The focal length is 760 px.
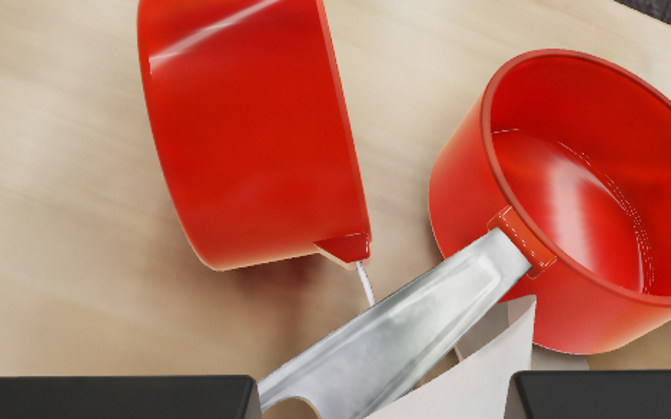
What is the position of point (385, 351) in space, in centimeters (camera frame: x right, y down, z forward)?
(0.9, 2.6, 14.1)

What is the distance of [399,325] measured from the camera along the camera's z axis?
5.65 inches

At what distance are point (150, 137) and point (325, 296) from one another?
5.9 cm

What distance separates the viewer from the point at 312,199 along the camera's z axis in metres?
0.138

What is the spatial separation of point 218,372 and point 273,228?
0.043m

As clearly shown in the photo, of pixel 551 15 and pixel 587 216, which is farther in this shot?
pixel 551 15

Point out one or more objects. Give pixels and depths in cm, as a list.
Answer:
- red measuring cup (212, 129): 13.2 cm

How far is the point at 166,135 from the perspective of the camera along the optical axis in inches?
5.20

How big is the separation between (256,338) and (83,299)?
0.124 ft

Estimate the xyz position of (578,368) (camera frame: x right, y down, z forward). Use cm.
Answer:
(6.0, 3.9, 19.0)

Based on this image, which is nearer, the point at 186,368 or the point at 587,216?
the point at 186,368

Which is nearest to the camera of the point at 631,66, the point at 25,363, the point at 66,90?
the point at 25,363

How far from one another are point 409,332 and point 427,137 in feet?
0.279

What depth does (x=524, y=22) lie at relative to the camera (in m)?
0.252

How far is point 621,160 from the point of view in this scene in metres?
0.218

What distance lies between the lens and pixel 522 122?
0.219 metres

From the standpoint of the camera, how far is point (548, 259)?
0.158 m

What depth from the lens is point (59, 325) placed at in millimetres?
164
